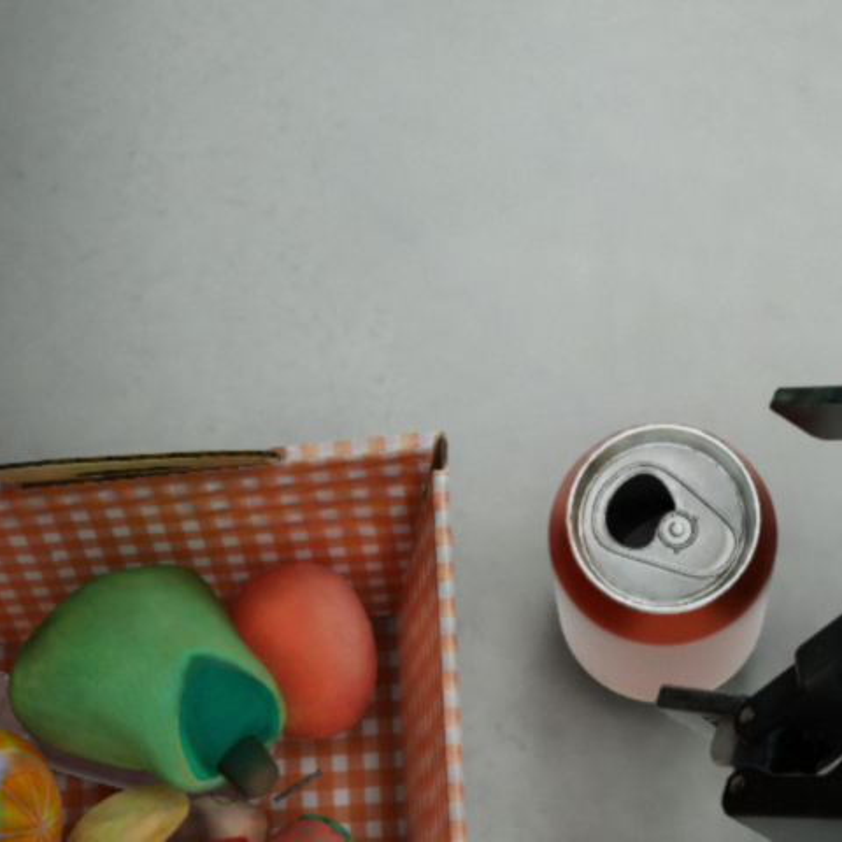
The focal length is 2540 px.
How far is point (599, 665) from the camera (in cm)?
77.4
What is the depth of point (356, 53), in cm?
88.1
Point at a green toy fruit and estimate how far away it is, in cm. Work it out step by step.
Location: (146, 692)
Edge pixels: (35, 629), (287, 715)
Span in pixels = sqrt((287 - 35)^2 + (715 - 629)^2) = 266 px
Actual span ≈ 7.9 cm
Distance from the camera = focal length * actual span / span in pixels = 2540 * 7.9 / 266 = 75.4 cm
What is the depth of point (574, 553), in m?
0.70
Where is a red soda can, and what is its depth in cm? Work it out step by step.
Location: (630, 553)
Edge pixels: (552, 578), (776, 543)
Span in pixels = sqrt((776 - 552)^2 + (578 - 543)^2) = 227 px
Actual span ≈ 6.4 cm
Distance from the camera = focal length * actual span / span in pixels = 2540 * 6.4 / 227 = 71.6 cm
